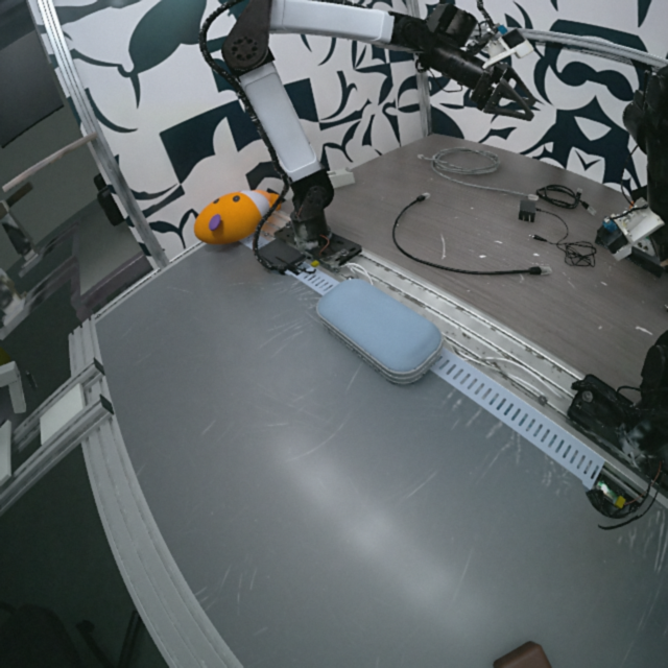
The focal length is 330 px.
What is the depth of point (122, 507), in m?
0.35
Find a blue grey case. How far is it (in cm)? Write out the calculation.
Position in the image: (371, 330)
Endpoints: (358, 354), (400, 302)
Span in the image = sqrt((400 - 358)^2 + (354 - 302)^2) = 67 px
Real span ≈ 8.7 cm
Depth = focal length * real span / span in the image = 330 * 8.7 / 67 = 42.9 cm
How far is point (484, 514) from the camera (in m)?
0.27
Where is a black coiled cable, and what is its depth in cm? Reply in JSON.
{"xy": [579, 192], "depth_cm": 60.7}
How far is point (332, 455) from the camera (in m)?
0.35
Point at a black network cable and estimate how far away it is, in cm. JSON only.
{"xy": [422, 196], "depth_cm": 67.5}
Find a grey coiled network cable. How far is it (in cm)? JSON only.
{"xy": [479, 151], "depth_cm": 83.8}
